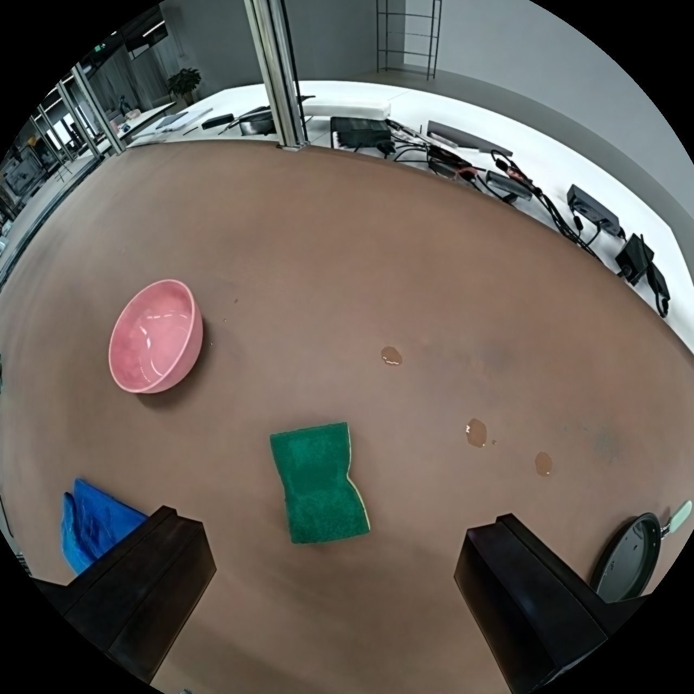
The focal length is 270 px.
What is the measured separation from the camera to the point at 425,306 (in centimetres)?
29.4

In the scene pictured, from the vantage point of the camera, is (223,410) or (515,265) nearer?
(223,410)

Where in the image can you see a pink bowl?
[156,319]

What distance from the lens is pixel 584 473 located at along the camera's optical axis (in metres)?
0.204

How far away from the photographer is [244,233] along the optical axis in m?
0.358

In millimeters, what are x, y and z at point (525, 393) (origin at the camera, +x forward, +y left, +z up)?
(248, -195, -51)

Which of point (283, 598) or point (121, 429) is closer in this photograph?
point (283, 598)

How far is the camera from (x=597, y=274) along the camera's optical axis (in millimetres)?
310

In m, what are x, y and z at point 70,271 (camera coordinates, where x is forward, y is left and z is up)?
(0.391, 0.673, 0.183)

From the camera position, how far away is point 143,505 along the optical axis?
21.4 centimetres

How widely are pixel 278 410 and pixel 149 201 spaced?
0.590 m

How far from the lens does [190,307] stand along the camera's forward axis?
28.6 centimetres

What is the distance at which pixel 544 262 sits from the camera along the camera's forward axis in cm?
31.8

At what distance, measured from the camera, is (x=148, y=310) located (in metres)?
0.280

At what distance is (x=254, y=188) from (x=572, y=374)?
567 mm

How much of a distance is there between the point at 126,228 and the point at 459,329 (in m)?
0.672

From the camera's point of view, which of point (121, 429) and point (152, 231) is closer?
point (121, 429)

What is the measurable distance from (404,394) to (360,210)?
27.2 centimetres
